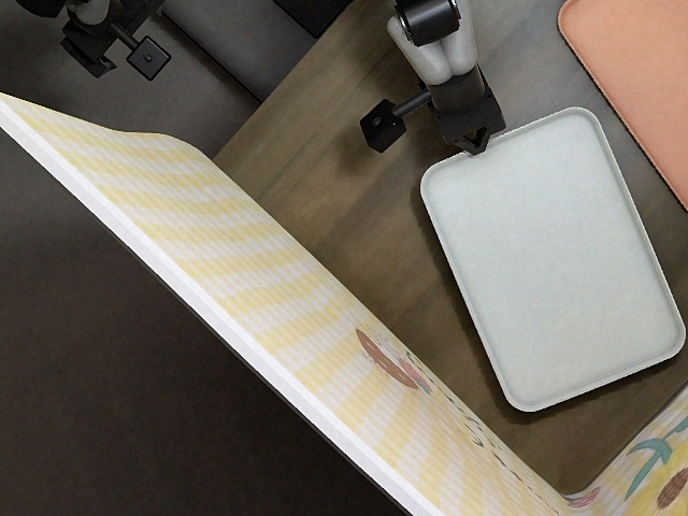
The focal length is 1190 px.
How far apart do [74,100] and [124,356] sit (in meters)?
0.488

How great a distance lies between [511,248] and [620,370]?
0.186m

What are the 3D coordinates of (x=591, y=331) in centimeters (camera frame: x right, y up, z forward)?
(28.2, -8.4, 135.7)

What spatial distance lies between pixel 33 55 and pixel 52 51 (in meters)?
0.036

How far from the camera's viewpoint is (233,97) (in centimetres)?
219.6

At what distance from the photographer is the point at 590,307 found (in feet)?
4.448

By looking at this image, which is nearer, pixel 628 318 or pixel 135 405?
pixel 628 318

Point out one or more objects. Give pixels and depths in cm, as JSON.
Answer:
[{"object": "white tray", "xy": [579, 301], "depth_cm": 135.6}]

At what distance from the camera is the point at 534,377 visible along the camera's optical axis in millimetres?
1364

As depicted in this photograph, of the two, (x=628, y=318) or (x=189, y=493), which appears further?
(x=189, y=493)

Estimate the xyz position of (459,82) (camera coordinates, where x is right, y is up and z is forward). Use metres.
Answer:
(0.118, 0.180, 1.217)

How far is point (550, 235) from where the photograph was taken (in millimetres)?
1357

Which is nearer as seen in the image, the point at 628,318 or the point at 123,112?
the point at 628,318

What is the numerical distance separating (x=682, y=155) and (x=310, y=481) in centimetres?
106.2

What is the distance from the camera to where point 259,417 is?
2.195m

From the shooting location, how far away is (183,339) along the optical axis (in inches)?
86.97

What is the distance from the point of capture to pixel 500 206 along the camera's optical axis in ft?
4.463

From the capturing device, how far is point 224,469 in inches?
86.71
